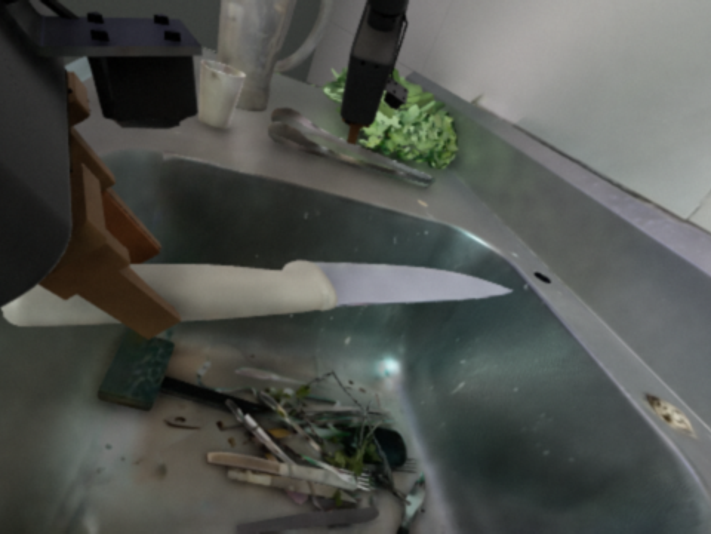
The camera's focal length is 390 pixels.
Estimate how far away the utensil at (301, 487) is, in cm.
48.2
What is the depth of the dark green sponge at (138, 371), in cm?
48.4
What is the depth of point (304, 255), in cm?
55.0
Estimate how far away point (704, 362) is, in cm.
35.9
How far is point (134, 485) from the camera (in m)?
0.424
